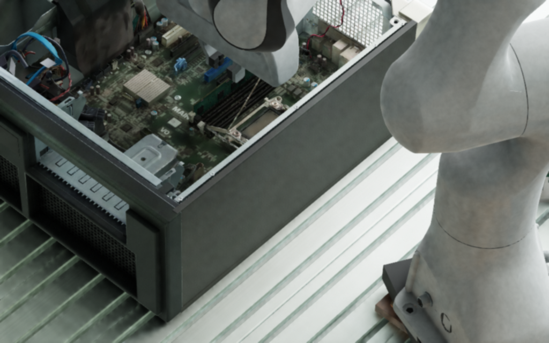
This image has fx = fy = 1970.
1. Let me know the depth of the point at (123, 57). Roughly is fine.
2.5 meters
2. Please report the distance between the lens and the point at (232, 88). Roughly is fine.
2.4 meters
3. Determine the distance from the point at (165, 256) to the point at (416, 51). Roughly is fine.
0.4 meters
4. How far off is the point at (416, 51) from whoever took this picture? Roughly is fine.
1.9 meters
5. Camera-to-point at (60, 111) range? Roughly is fine.
2.2 meters
